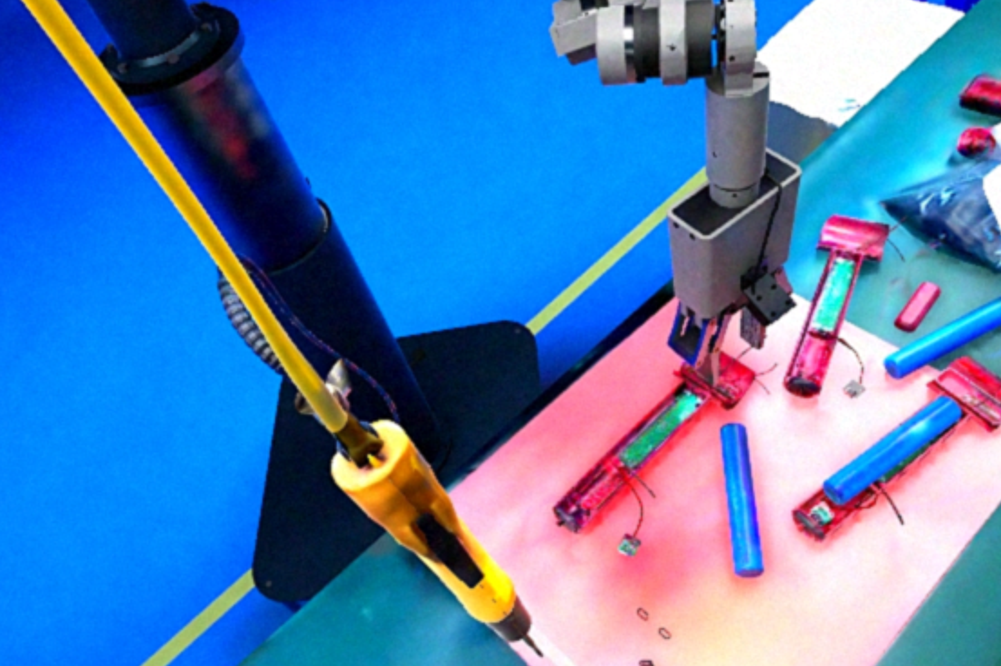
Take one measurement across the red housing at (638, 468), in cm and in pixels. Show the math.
Actual size ≈ 23.5 cm
Opposite edges: (578, 533), (739, 362)
Size in the image = √((739 - 578)² + (533 - 362)²) = 235 px
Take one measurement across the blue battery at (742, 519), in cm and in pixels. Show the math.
Actual size ≈ 14.2 cm
Opposite edges: (733, 423), (749, 578)
Size in the image = √((749 - 733)² + (578 - 423)²) = 156 px
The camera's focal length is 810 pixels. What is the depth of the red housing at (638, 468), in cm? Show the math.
Depth = focal length × actual size / size in the image = 810 × 23.5 / 235 = 81.0 cm
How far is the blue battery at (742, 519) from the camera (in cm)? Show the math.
Depth = focal length × actual size / size in the image = 810 × 14.2 / 156 = 73.7 cm
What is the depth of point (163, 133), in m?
0.86
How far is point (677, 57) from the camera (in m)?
0.47
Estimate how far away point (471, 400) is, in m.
1.54
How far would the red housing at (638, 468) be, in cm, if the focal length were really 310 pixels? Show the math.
Depth = focal length × actual size / size in the image = 310 × 23.5 / 235 = 31.0 cm
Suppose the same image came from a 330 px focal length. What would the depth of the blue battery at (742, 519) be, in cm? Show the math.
Depth = focal length × actual size / size in the image = 330 × 14.2 / 156 = 30.0 cm
